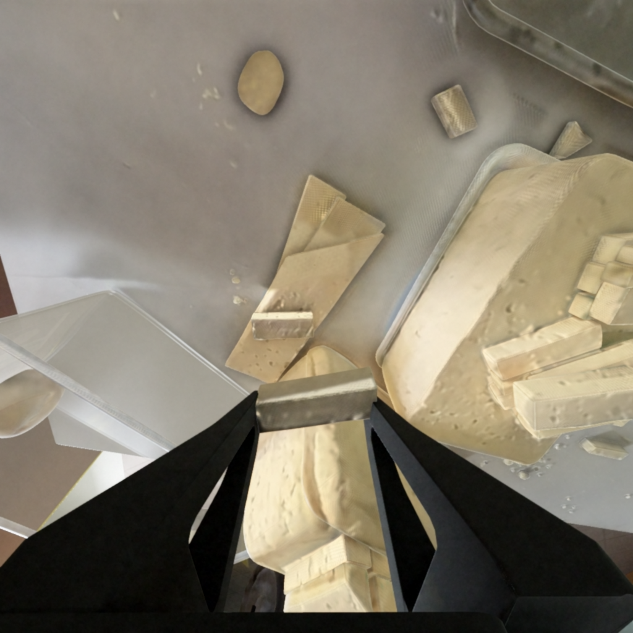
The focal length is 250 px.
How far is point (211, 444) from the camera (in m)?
0.065
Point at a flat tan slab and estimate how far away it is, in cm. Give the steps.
Position in the image: (326, 227)
Opposite edges: (286, 244), (357, 272)
Apparent span = sqrt((357 - 286)^2 + (272 - 244)^2) = 76 px
True span: about 5.9 cm
Depth = focal length * true span / apparent span = 250 * 5.9 / 76 = 19.4 cm
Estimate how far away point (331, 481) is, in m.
0.126
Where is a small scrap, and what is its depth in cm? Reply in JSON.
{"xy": [563, 148], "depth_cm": 16.2}
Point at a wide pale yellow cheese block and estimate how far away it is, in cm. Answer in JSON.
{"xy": [521, 222], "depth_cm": 12.6}
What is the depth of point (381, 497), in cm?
8.7
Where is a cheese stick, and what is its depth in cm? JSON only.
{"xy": [611, 398], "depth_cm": 10.7}
